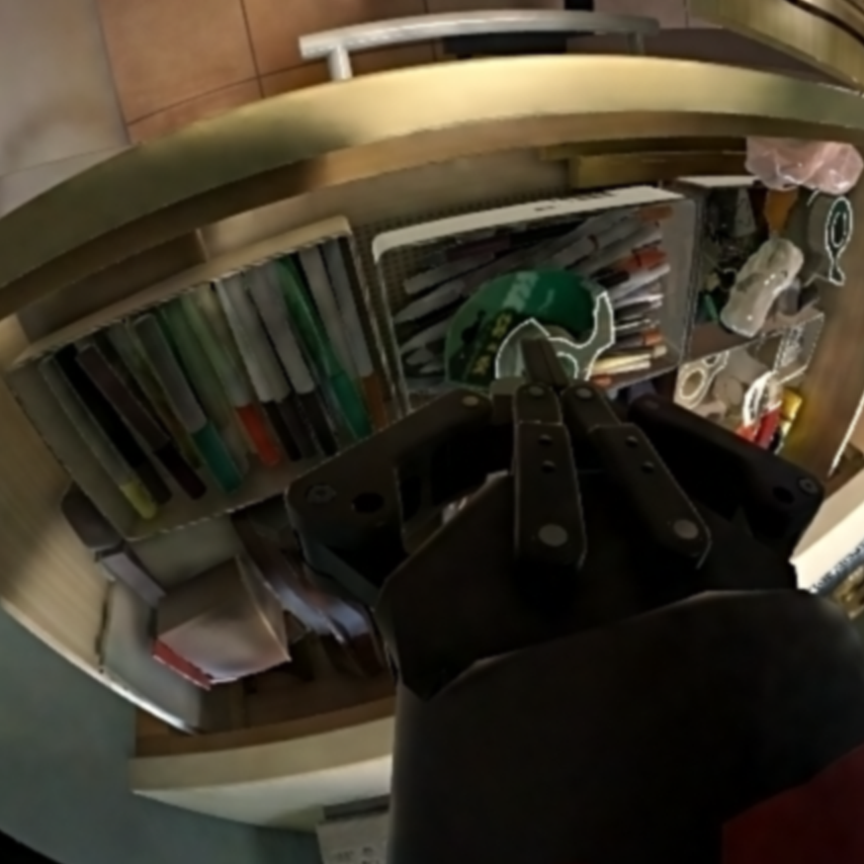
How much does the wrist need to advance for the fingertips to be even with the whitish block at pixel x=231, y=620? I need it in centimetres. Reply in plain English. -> The remaining forward travel before the fingers are even with the whitish block at pixel x=231, y=620 is 3.6 cm.
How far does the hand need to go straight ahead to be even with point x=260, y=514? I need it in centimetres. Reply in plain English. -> Along the tool axis, point x=260, y=514 sits beyond the tool tip by 7.3 cm.
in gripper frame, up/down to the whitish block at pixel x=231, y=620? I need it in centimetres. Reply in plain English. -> Looking through the wrist camera, the vertical separation between the gripper's forward line and the whitish block at pixel x=231, y=620 is 24.4 cm down.
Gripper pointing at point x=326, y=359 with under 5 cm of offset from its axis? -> No
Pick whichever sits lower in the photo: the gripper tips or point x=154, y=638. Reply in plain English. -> In the photo, point x=154, y=638 appears lower than the gripper tips.
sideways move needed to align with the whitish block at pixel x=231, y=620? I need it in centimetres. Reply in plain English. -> Measured left/right from the fingertips, the whitish block at pixel x=231, y=620 sits 20.1 cm left.
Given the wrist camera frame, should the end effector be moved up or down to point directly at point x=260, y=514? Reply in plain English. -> Aiming the end effector at point x=260, y=514 requires, in the camera image, a move down.
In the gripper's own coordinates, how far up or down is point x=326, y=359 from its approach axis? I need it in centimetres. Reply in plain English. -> The gripper's vertical error to point x=326, y=359, expressed in its own frame, is 4.7 cm down.
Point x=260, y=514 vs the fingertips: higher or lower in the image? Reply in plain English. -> In the image, point x=260, y=514 appears lower than the fingertips.
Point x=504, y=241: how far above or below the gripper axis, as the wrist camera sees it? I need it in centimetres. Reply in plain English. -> Looking through the wrist camera, the vertical separation between the gripper's forward line and point x=504, y=241 is 1.9 cm up.
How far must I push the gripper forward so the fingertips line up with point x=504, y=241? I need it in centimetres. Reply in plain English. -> Looking down the gripper's axis, the fingertips are behind point x=504, y=241 by 13.1 cm.
